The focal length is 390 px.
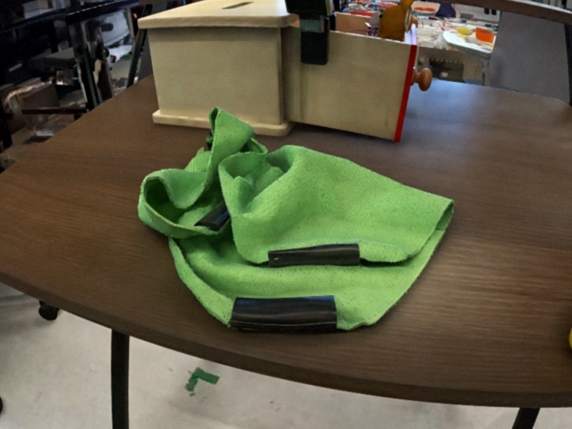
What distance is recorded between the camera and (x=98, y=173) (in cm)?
30.4

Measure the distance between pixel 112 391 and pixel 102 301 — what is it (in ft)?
1.736

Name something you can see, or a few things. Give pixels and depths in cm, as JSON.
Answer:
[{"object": "green cloth", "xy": [267, 246], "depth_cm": 21.2}, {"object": "plush toy", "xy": [387, 24], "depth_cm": 31.8}]

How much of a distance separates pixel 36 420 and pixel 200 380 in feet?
1.468

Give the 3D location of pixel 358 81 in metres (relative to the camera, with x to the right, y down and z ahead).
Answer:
(0.062, -0.111, 0.308)

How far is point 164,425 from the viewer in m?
0.770

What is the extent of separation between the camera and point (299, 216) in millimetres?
225

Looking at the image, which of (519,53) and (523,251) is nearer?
(523,251)

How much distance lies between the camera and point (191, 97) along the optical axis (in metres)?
0.355

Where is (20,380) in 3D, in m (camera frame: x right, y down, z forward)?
(-0.711, 0.467, 0.812)

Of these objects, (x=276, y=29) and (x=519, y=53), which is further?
(x=519, y=53)

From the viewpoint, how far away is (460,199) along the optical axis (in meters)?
0.260

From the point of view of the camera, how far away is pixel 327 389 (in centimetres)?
85.5

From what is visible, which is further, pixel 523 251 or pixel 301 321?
pixel 523 251

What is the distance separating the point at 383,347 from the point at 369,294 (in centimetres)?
3.0

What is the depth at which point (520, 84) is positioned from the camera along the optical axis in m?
0.918

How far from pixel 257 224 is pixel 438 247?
0.358 ft

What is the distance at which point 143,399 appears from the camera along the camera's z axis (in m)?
0.822
